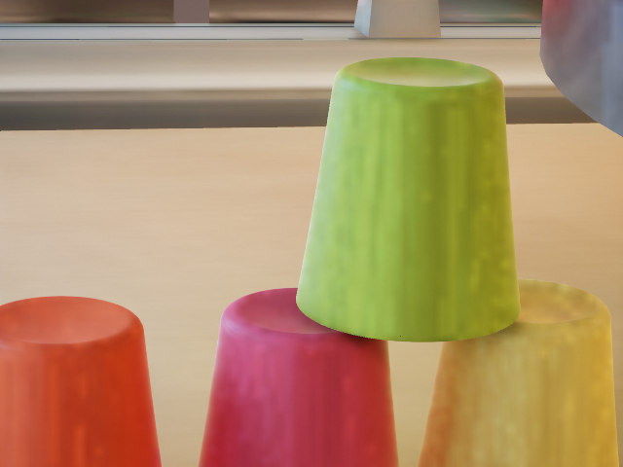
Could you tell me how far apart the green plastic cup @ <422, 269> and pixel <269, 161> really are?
55.0 centimetres.

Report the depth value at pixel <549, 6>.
17.2 centimetres.

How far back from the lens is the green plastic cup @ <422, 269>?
58.6 centimetres.

